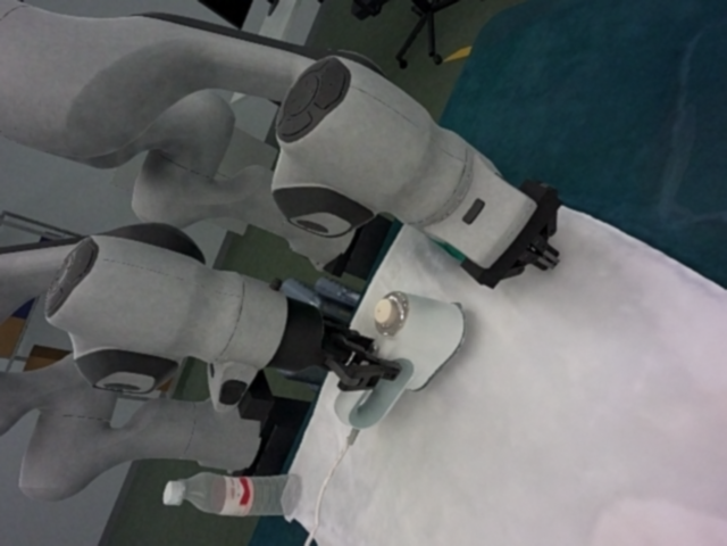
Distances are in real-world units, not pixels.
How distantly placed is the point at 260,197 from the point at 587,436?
1.983ft

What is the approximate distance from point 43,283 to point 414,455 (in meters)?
0.492

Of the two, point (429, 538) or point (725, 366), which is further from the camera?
point (429, 538)

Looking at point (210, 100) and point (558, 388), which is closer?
point (558, 388)

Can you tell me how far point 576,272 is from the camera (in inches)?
17.85

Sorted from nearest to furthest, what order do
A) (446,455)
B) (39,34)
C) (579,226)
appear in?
(39,34) → (579,226) → (446,455)

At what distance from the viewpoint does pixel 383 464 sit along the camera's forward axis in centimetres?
58.7

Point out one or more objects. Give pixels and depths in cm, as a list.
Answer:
- white handheld steamer (423, 347): 48.5 cm
- clear water bottle (220, 496): 60.7 cm

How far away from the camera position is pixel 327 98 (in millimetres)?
268

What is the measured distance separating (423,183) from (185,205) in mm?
510

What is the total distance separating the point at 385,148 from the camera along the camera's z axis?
0.284 m

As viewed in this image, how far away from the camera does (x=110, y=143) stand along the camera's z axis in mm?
354

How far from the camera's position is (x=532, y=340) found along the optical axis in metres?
0.468

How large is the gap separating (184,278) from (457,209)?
23.1 centimetres

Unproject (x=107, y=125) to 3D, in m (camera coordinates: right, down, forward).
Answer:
(-0.212, -0.122, 0.335)

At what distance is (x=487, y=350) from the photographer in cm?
50.9

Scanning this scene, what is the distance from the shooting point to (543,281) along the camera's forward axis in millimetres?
484

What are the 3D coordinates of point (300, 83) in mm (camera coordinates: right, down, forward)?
(-46, -139, 297)
